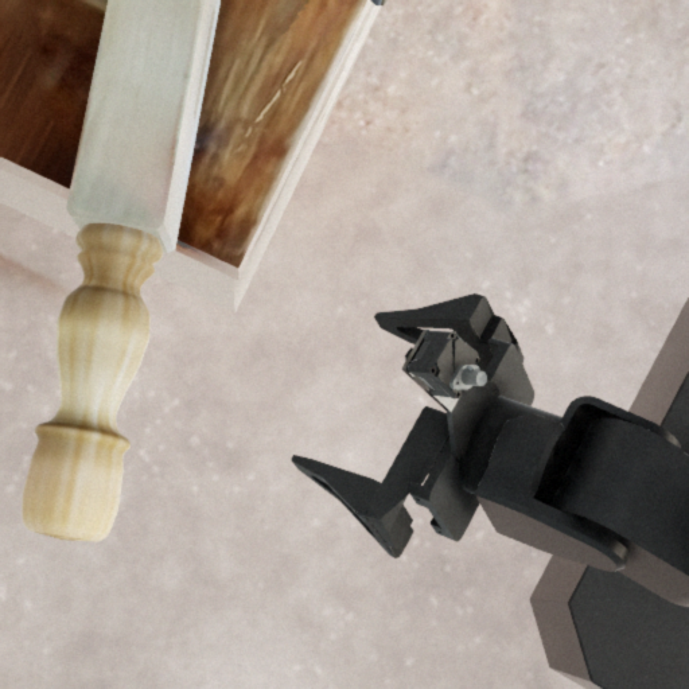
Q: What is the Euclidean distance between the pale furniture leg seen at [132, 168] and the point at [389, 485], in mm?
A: Approx. 306 millimetres
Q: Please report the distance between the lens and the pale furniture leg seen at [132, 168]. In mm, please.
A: Approx. 865 millimetres
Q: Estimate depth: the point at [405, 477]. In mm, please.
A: Approx. 696 millimetres
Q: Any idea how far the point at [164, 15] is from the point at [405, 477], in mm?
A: Approx. 385 millimetres
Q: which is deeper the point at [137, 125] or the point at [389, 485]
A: The point at [137, 125]
